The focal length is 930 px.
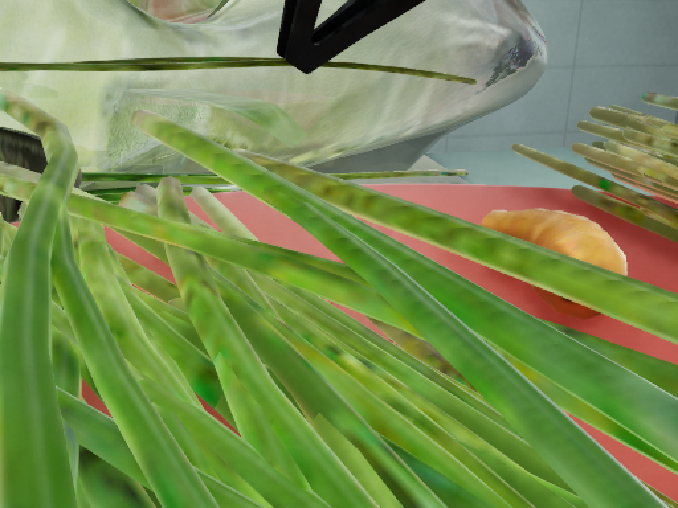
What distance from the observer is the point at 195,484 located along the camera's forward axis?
0.246 feet

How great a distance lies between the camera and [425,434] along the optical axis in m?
0.117

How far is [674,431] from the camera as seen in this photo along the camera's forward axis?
0.085m

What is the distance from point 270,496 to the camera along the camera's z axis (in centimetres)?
9.3

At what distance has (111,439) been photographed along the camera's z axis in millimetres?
101

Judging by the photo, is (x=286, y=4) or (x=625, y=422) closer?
(x=625, y=422)

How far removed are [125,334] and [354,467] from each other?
0.040 meters

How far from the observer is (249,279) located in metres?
0.160

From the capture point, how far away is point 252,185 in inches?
5.86

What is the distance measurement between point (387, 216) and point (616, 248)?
0.076 m

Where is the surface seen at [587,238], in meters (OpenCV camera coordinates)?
(0.054, -0.003, 0.201)

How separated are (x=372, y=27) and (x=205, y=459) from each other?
1.270ft

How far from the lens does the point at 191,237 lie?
0.148 metres

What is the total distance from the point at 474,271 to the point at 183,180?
0.305 m

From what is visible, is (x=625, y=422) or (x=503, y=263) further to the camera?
(x=503, y=263)

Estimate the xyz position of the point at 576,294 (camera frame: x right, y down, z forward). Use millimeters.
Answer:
(29, 5, 113)

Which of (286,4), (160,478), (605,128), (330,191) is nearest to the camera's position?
(160,478)
